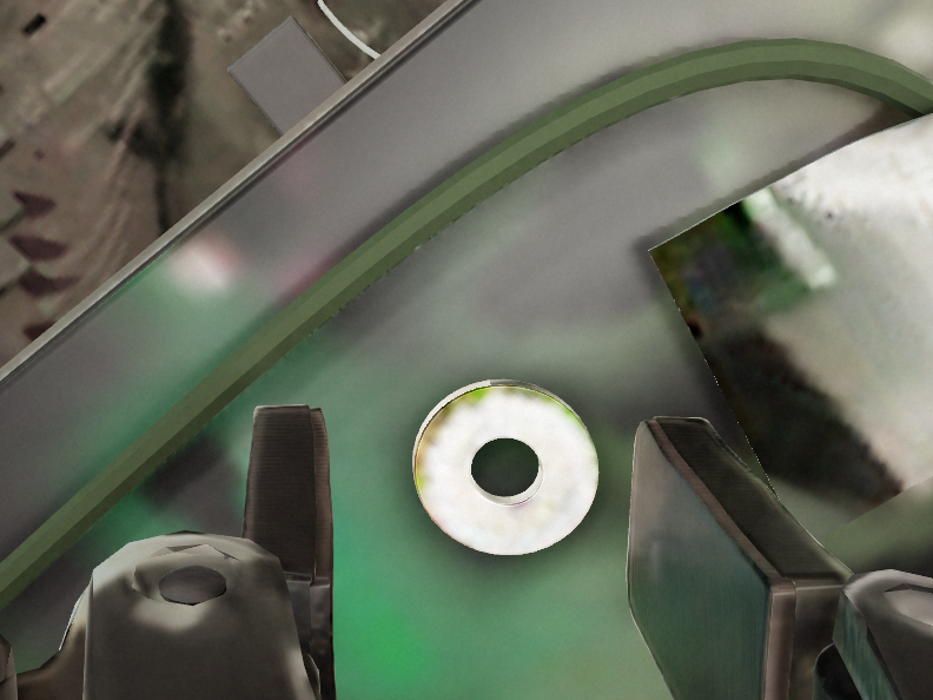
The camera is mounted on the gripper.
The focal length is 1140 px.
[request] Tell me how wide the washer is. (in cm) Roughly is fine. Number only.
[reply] 2
